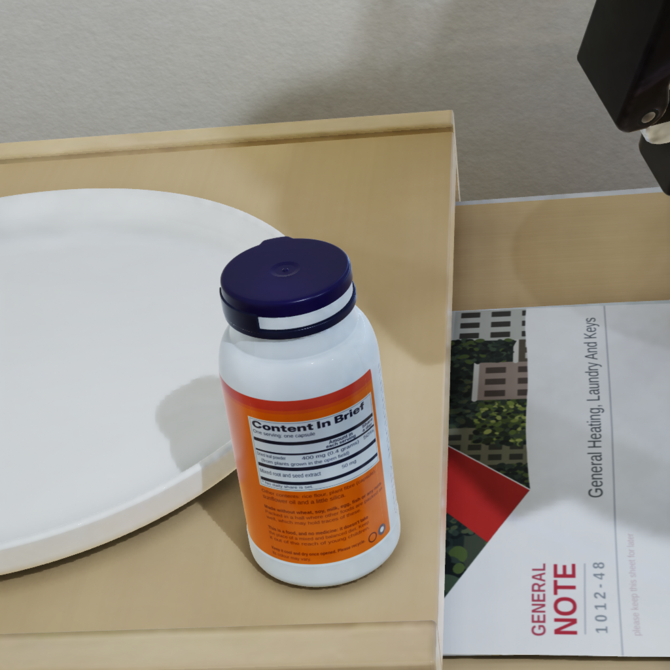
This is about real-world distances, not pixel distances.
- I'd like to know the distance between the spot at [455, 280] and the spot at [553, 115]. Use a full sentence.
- The straight-line distance between the spot at [455, 280] and the spot at [553, 115] is 21.6 cm.
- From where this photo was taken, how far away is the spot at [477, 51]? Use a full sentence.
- In camera coordinates, the spot at [477, 51] has a depth of 86.2 cm.
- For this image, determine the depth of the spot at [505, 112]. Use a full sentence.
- The distance from the camera to the spot at [505, 112] is 88.1 cm.
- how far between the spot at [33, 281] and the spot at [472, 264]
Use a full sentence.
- A straight line from the spot at [33, 281] to the spot at [472, 264] would be 20.4 cm long.
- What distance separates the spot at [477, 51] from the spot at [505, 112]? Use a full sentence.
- From the spot at [477, 51] to the spot at [505, 112] it is 4.1 cm.
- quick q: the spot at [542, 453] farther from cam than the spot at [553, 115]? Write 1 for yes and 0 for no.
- 0
